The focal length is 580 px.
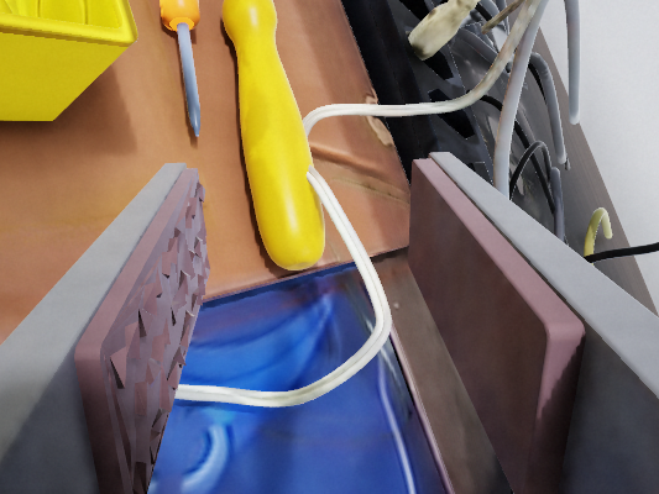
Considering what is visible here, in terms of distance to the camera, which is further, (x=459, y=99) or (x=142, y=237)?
(x=459, y=99)

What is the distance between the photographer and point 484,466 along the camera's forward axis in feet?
0.87

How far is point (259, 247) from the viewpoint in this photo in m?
0.19

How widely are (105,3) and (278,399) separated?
11.5cm

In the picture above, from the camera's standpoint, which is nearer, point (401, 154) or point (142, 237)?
point (142, 237)

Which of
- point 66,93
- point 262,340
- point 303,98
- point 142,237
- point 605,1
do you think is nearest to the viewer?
point 142,237

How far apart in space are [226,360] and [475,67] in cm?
29.3

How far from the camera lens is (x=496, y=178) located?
24.1cm

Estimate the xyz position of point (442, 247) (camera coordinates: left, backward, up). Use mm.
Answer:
(-15, -78, 0)

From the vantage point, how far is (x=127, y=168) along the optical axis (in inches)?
6.61

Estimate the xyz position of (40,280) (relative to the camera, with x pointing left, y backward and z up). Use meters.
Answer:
(0.072, -0.140, -0.008)

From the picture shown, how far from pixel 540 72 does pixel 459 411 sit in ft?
0.61

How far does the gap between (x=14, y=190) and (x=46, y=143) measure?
0.02 m

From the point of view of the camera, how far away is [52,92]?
139mm

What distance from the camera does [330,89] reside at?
25.2cm

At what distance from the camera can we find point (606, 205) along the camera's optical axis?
1.574ft

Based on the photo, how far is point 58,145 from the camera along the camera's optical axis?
155mm

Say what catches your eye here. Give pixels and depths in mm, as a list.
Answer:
- long yellow screwdriver (267,164): 183 mm
- orange screwdriver (182,22): 191 mm
- white electrical cord (262,399): 170 mm
